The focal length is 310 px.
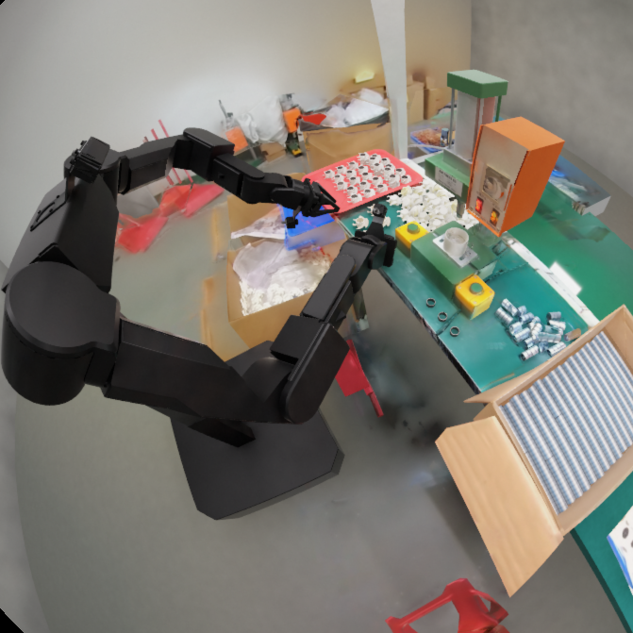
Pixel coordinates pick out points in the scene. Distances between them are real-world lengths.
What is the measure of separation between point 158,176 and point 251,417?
582 millimetres

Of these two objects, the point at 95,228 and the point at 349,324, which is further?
the point at 349,324

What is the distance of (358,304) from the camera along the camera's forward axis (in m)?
1.361

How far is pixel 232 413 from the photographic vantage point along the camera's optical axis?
0.400 meters

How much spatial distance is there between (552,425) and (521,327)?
0.233 metres

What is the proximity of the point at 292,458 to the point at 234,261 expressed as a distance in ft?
2.936

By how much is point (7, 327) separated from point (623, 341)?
1002mm

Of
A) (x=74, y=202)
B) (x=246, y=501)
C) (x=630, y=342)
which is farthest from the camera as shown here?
(x=246, y=501)

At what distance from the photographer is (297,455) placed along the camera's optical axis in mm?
1036

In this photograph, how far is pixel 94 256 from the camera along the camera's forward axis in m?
0.334

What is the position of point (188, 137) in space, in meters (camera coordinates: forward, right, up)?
(0.685, -0.350, 0.472)

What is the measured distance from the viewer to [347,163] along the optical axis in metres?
1.037

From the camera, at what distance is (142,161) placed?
54.6 centimetres

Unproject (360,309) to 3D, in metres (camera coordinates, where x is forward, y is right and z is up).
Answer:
(1.397, 0.201, 0.030)

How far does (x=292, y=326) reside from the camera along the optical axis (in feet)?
1.744

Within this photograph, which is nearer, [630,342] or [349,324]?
[630,342]

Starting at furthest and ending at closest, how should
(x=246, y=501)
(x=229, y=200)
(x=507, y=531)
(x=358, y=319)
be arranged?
(x=229, y=200)
(x=358, y=319)
(x=246, y=501)
(x=507, y=531)

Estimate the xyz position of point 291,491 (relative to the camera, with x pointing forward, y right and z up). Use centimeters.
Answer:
(98.4, -9.7, -61.9)

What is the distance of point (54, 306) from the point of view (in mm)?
225

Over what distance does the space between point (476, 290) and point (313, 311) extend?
0.358m

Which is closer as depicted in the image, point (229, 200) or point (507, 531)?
point (507, 531)

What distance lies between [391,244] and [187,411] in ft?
1.754

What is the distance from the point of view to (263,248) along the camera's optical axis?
1.468m
